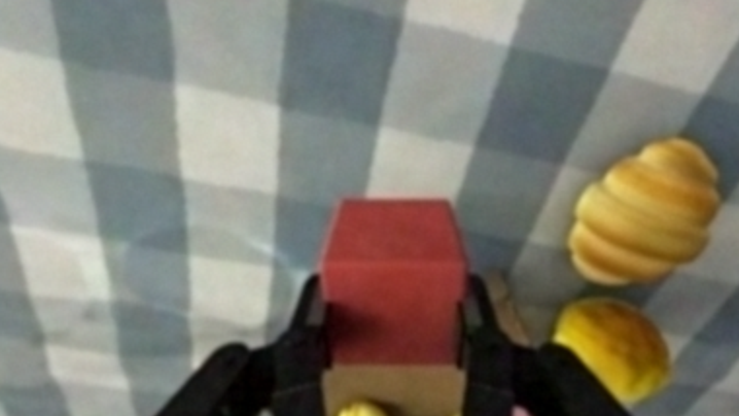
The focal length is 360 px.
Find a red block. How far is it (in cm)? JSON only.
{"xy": [407, 253], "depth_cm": 12.3}
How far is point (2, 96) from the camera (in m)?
0.187
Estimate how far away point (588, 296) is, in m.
0.256
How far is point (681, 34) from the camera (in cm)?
17.5
